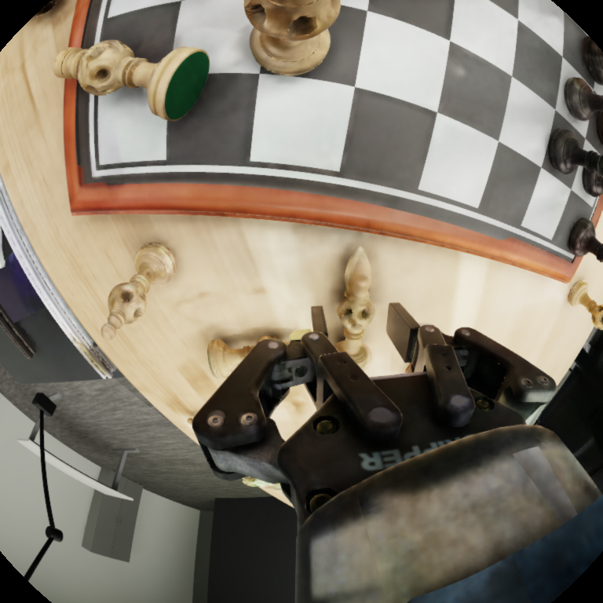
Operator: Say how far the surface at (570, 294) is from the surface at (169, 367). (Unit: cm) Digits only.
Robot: 39.9
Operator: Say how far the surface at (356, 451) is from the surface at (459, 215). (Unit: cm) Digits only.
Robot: 12.4
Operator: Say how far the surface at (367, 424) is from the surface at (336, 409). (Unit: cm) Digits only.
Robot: 1.6
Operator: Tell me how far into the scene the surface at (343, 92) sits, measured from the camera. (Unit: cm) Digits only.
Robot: 8.7
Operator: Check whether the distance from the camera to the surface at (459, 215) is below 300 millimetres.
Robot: Yep
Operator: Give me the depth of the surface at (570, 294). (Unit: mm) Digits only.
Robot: 177
